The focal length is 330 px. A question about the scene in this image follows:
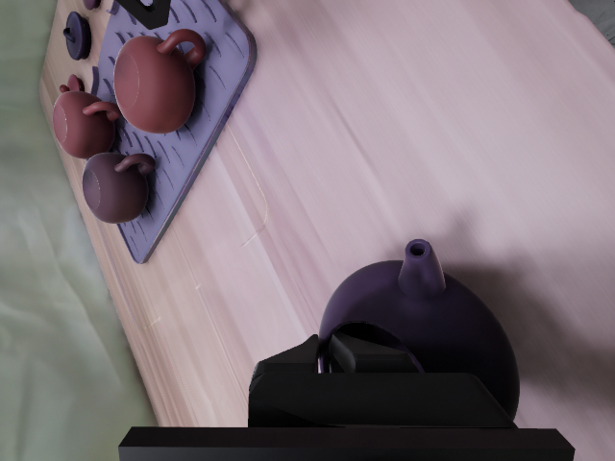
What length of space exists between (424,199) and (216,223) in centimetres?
20.6

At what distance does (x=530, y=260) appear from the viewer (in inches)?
6.62

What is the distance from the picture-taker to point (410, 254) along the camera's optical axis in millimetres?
124

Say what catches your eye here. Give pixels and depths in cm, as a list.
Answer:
- red teapot (153, 60): 26.4 cm
- dark purple teapot lid (81, 32): 42.8 cm

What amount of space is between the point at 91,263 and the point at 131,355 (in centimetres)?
16.3

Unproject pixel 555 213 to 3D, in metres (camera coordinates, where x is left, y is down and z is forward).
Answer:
(-0.121, -0.008, 0.159)

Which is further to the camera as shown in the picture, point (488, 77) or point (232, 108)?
point (232, 108)

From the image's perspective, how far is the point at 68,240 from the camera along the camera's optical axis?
1.738ft

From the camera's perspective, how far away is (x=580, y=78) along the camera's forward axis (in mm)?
147

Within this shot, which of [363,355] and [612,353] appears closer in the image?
[363,355]

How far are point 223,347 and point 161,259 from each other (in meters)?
0.138

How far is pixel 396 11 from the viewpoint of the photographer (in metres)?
0.193

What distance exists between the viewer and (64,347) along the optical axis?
17.63 inches

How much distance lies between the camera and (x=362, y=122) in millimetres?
215

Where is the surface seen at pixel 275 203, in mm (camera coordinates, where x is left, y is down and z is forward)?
(27, -23, 273)

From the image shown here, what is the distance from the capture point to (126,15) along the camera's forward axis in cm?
37.7

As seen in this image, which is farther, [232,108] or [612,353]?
[232,108]

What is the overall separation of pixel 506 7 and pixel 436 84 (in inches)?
1.72
